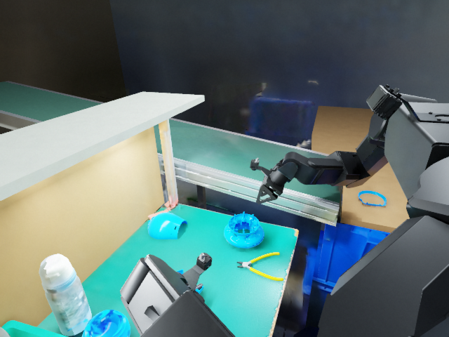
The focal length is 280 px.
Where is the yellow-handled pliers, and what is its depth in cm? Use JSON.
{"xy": [245, 264], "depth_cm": 89.5}
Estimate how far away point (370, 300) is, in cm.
27.1
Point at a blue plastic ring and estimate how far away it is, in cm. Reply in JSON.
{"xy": [255, 222], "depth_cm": 101.3}
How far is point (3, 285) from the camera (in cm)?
63.4
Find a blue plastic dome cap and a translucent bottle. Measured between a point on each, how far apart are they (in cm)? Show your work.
Blue plastic dome cap: at (161, 231), depth ≈ 102.2 cm
Translucent bottle: at (71, 301), depth ≈ 65.4 cm
Offset in the image plane ≈ 15.4 cm
Depth offset = 102.2 - 65.4 = 36.8 cm
Total distance = √(offset in the image plane² + depth offset²) = √(15.4² + 36.8²) = 39.9 cm
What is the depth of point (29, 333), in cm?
62.8
